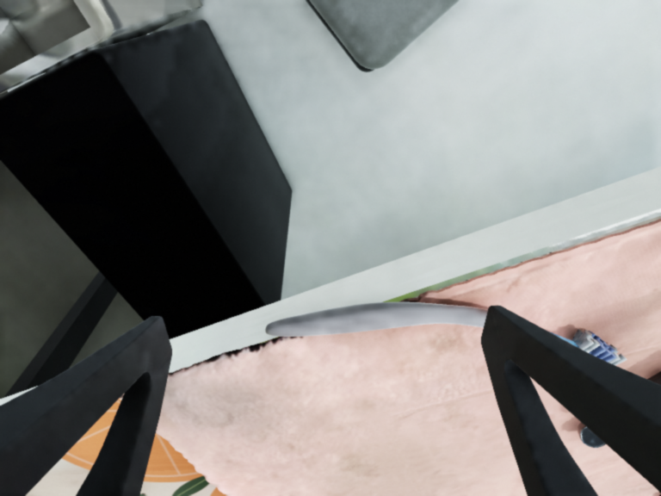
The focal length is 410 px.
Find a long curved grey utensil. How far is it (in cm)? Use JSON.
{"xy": [367, 321], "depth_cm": 19.7}
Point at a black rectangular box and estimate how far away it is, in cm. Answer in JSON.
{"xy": [164, 120], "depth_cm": 47.4}
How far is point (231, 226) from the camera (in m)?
0.55
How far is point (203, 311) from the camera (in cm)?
56.8
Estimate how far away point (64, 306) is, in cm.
78.9
